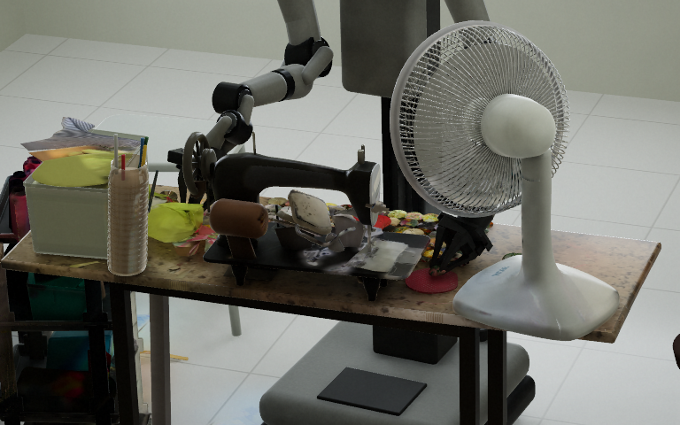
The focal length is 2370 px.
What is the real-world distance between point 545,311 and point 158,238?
30.94 inches

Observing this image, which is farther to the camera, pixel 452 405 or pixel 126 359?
pixel 452 405

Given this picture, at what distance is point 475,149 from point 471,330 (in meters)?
0.34

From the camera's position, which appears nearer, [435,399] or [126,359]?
[126,359]

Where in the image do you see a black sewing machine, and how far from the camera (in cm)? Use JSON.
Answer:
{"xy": [246, 243], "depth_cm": 428.5}

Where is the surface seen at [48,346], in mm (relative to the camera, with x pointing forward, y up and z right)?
(5238, -297, -645)

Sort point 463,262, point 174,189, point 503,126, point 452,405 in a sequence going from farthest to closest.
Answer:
point 452,405
point 174,189
point 463,262
point 503,126

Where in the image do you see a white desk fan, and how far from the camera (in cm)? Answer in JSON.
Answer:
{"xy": [520, 142], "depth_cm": 403.6}

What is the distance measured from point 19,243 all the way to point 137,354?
2.937ft

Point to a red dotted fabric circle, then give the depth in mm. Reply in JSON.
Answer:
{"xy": [421, 282], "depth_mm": 4327}

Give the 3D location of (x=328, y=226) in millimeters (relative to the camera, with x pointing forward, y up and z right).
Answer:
(4287, -25, -20)

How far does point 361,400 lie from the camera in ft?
16.83

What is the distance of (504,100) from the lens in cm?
407.9

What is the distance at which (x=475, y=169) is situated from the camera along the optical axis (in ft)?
13.51

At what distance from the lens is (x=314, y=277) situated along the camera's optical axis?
4.37 metres

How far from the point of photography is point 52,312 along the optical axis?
504.6 centimetres

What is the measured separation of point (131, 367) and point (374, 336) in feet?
3.04

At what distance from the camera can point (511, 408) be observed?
5293 millimetres

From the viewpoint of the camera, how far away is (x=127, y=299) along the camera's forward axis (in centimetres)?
447.6

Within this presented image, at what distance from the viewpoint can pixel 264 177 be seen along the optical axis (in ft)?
14.01
